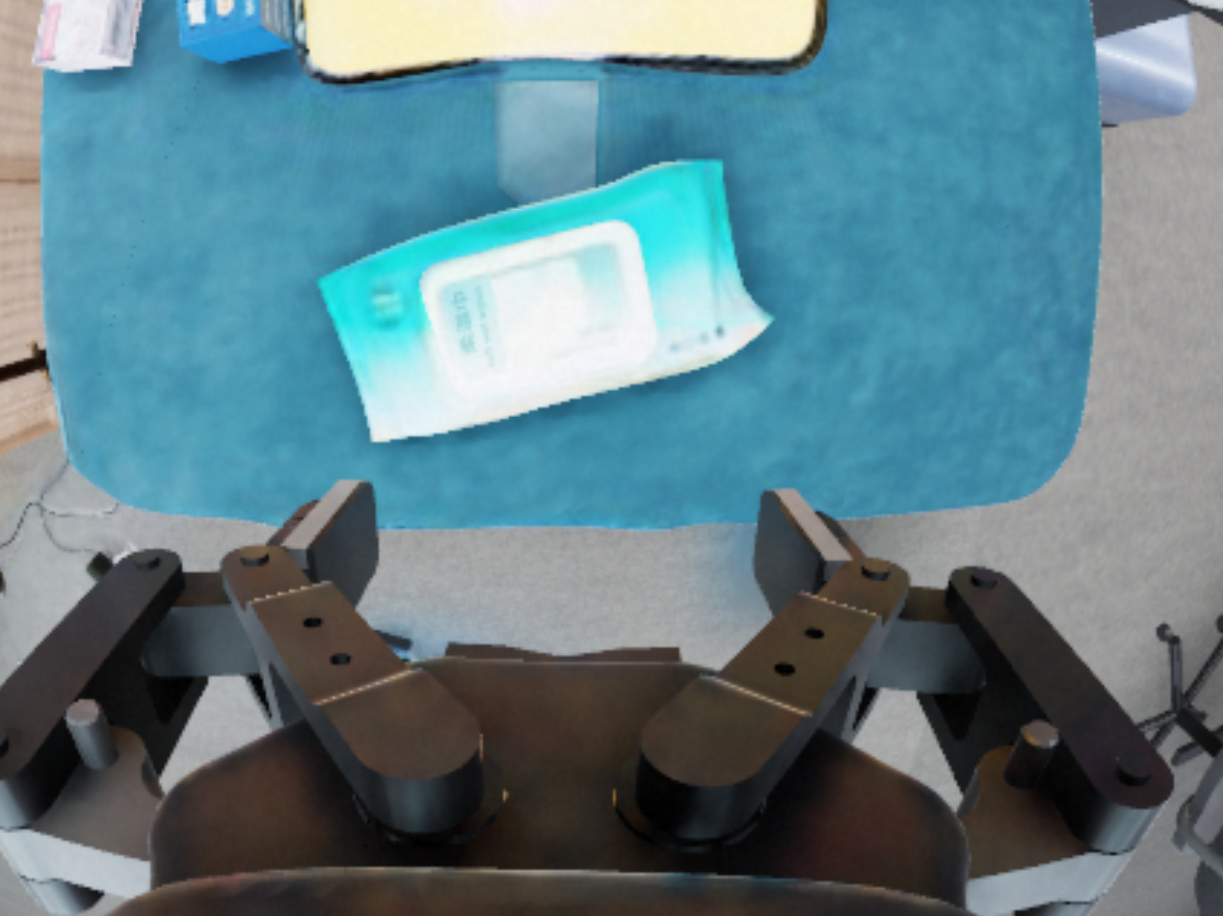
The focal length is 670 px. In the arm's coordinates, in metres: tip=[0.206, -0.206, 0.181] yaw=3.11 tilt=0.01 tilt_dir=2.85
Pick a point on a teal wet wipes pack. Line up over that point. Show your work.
Teal wet wipes pack: at (542, 267)
Going straight down, the gripper lands at: (566, 369)
Offset right in the picture: about -0.012 m
Offset up in the picture: about 0.048 m
Picture right, in the arm's axes = (cos(yaw), sin(yaw)) = (cos(3.11), sin(3.11)) = (-1.000, 0.032)
Picture up, in the arm's axes = (-sin(yaw), cos(yaw)) = (-0.032, -1.000)
Move = offset right * picture right + offset up * picture up = -0.012 * (-1.000, 0.032) + 0.048 * (-0.032, -1.000) = (0.010, -0.048) m
Goal = tip + move = (0.206, -0.206) + (0.010, -0.048) = (0.216, -0.254) m
Length of the move = sqrt(0.010^2 + (-0.048)^2) = 0.049 m
Lined up before the move (within 0.02 m)? 0.049 >= 0.02, so no
